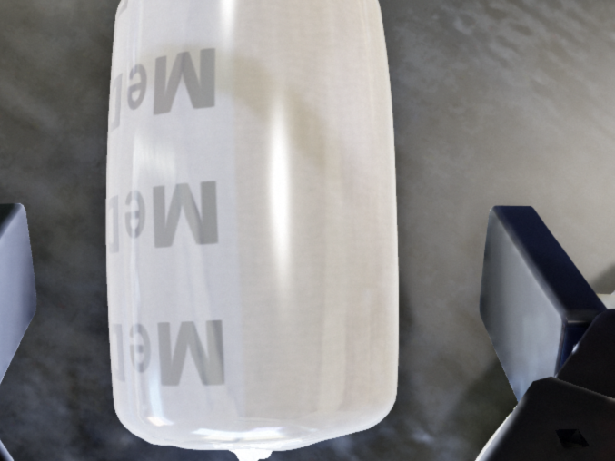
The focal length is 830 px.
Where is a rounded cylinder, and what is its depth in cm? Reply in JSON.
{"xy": [250, 356], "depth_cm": 12.3}
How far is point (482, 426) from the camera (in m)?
0.17
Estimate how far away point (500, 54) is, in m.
0.18
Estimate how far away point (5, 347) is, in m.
0.13
